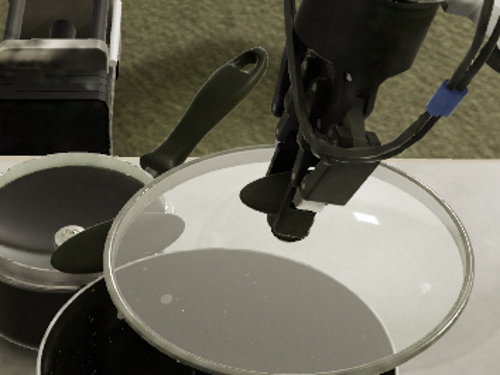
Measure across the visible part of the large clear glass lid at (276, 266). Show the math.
Actual size ~ 23.2 cm
Edges: (106, 240), (468, 297)
Size in pixels = sqrt((468 - 106)**2 + (297 - 240)**2) = 366 px
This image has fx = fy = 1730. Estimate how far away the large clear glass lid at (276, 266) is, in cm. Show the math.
Distance from the camera = focal length * actual size / size in pixels = 1730 * 23.2 / 366 = 109.7 cm
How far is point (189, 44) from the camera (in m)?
2.44
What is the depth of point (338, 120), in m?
1.00
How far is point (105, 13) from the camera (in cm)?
217.6
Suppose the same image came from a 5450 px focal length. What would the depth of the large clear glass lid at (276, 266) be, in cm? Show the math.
Distance from the camera = focal length * actual size / size in pixels = 5450 * 23.2 / 366 = 345.5 cm
